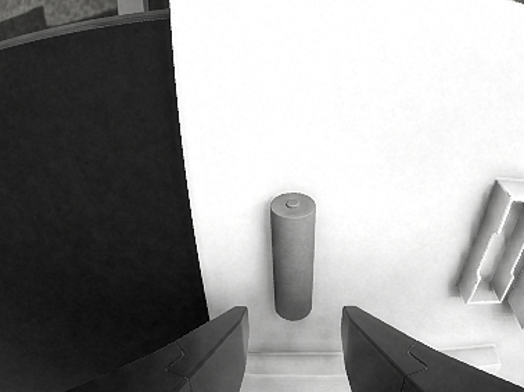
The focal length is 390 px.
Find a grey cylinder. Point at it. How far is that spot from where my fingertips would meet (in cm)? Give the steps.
Where the fingertips would meet: at (295, 315), depth: about 12.0 cm
Grey cylinder: at (289, 209), depth: about 12.5 cm
Forward = object depth - fingertip depth = 12.5 - 12.0 = 0.5 cm
Right of the fingertips: about -0.2 cm
Down from the fingertips: about -3.3 cm
Total distance = sqrt(forward^2 + right^2 + down^2) = sqrt(0.5^2 + (-0.2)^2 + (-3.3)^2) = 3.3 cm
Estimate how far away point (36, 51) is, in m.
0.104
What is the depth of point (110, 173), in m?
0.136
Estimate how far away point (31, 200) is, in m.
0.142
